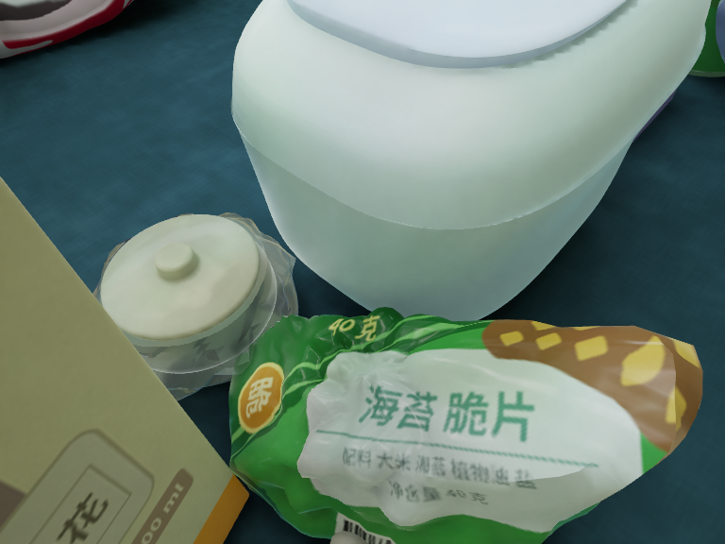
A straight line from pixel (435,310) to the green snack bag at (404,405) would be four centimetres long.
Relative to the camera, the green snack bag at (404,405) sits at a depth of thirteen centimetres.
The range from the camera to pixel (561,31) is twelve centimetres.
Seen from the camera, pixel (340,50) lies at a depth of thirteen centimetres.
